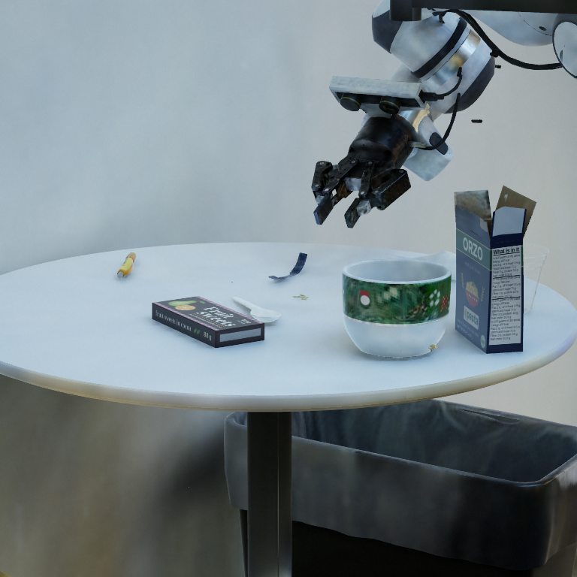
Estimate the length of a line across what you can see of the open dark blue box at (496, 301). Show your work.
Physical size ≈ 16.1 cm
Edge pixels: (495, 209), (497, 353)
Size in pixels = √((497 − 495)² + (353 − 209)²) = 144 px
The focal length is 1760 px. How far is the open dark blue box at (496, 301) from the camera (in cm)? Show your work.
Distance from the camera = focal length × physical size / size in pixels = 1760 × 16.1 / 144 = 196.8 cm
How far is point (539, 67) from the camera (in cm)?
216.4
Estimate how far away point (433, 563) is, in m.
2.54
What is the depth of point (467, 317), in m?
1.98
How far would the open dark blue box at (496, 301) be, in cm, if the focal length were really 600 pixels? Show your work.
Distance from the camera = focal length × physical size / size in pixels = 600 × 16.1 / 144 = 67.1 cm
